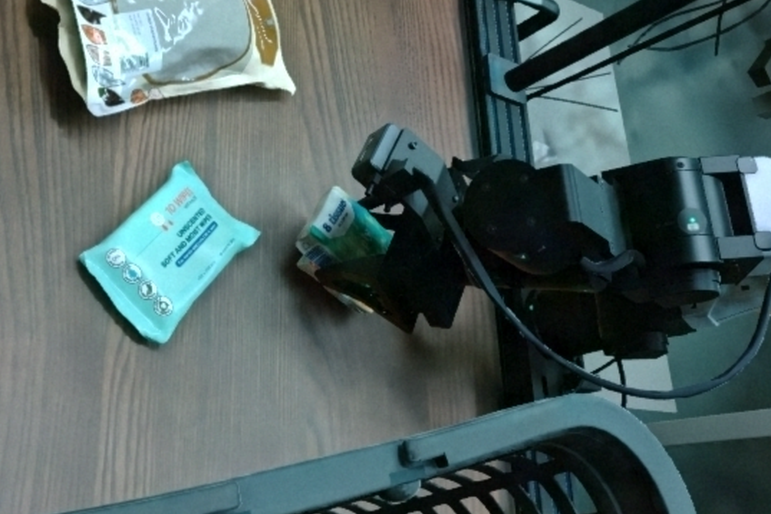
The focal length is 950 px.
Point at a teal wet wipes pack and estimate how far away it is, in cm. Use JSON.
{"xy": [141, 273], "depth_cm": 64.4}
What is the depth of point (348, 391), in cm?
73.3
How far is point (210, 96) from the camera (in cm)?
76.0
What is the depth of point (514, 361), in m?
0.82
